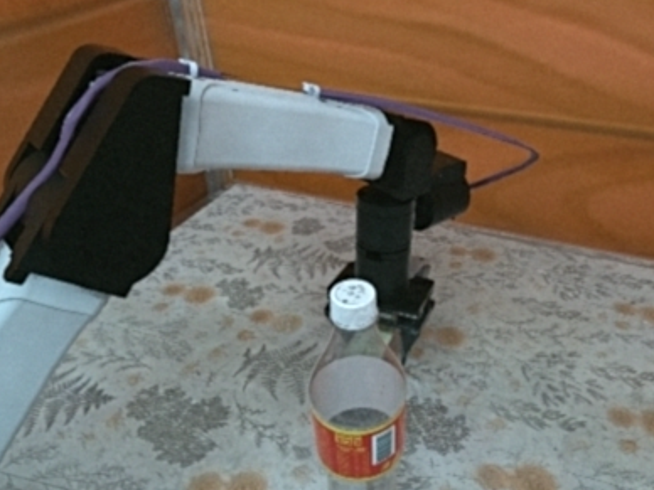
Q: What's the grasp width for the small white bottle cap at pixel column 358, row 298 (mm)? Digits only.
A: 28
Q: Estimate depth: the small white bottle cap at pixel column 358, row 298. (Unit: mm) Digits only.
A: 322
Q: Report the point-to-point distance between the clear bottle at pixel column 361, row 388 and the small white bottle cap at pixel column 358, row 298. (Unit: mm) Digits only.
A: 63
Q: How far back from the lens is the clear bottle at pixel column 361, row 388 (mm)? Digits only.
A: 343
